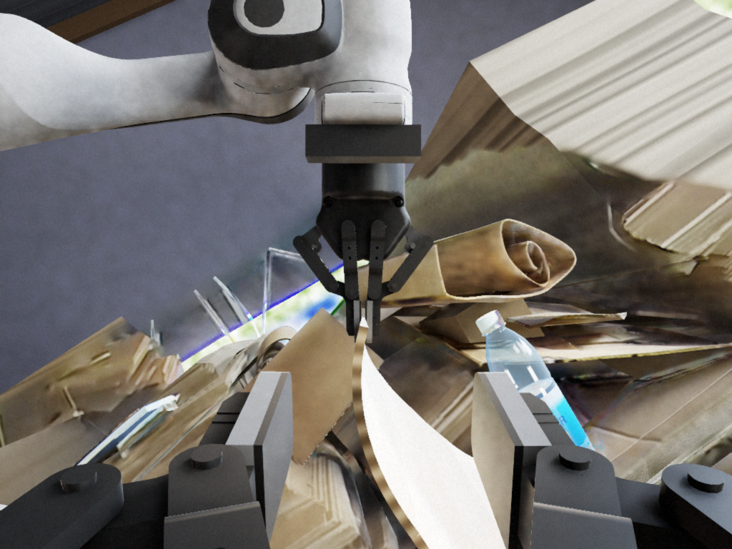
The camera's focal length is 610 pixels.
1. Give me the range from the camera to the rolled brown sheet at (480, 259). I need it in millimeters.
Close to 846 mm.
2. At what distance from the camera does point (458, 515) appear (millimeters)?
258 mm, roughly.
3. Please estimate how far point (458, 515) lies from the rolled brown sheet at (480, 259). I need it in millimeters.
Around 613 mm.
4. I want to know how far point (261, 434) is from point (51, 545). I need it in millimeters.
The distance is about 38 mm.
